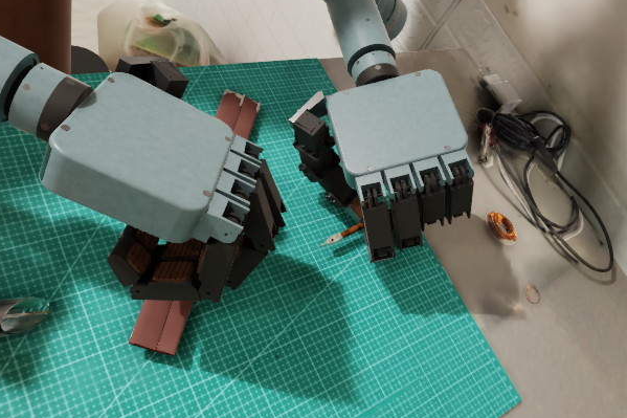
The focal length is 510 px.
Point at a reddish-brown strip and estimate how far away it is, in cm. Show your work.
Position in the image: (158, 334)
Edge pixels: (139, 315), (183, 329)
Size in the image = √((183 - 139)² + (329 - 315)²) = 46 px
Real size ≈ 3.4 cm
Distance from the camera = focal length × real size / size in the image = 510 × 3.4 / 46 = 37.7 cm
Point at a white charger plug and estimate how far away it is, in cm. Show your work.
Position in the image: (505, 103)
Edge pixels: (481, 78), (512, 109)
Size in the image = √((512 - 481)² + (109 - 78)²) = 44 px
Real size ≈ 6.5 cm
Distance from the camera = focal length × real size / size in the image = 510 × 6.5 / 44 = 75.3 cm
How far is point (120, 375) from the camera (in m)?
0.37
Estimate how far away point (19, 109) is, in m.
0.29
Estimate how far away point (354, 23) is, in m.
0.49
